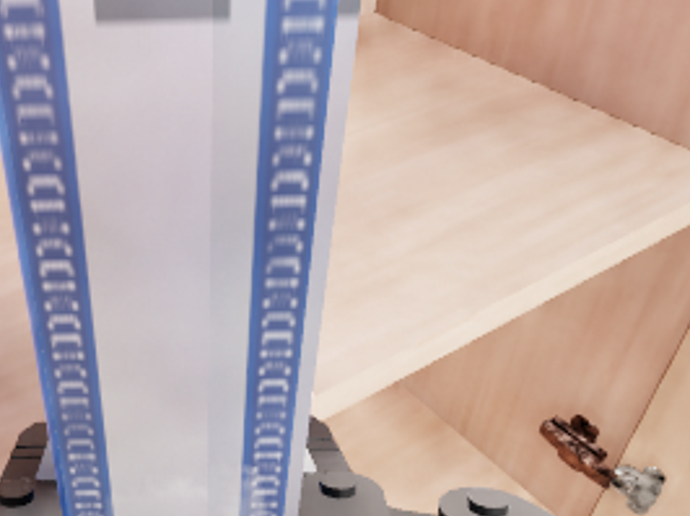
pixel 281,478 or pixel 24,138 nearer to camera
pixel 24,138

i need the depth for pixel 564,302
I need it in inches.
around 32.6 inches

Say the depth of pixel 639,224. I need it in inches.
around 23.6 inches

